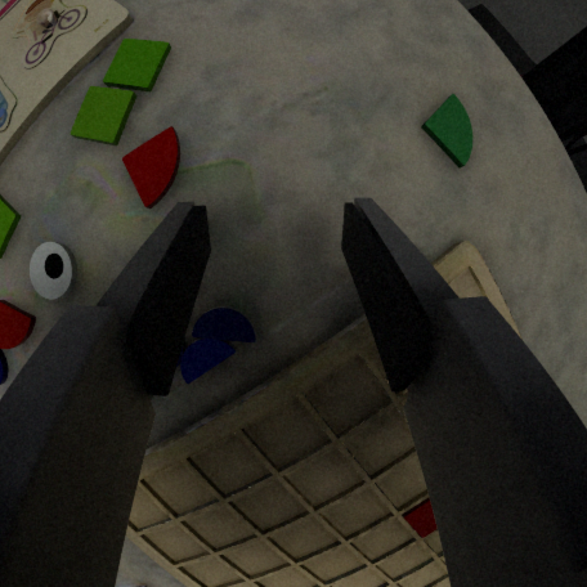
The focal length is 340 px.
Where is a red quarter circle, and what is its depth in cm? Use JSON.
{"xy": [153, 169], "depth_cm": 12.6}
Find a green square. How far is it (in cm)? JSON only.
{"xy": [110, 116], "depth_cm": 12.7}
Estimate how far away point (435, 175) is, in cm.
12.8
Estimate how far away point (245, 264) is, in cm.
13.0
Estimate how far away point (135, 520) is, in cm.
12.6
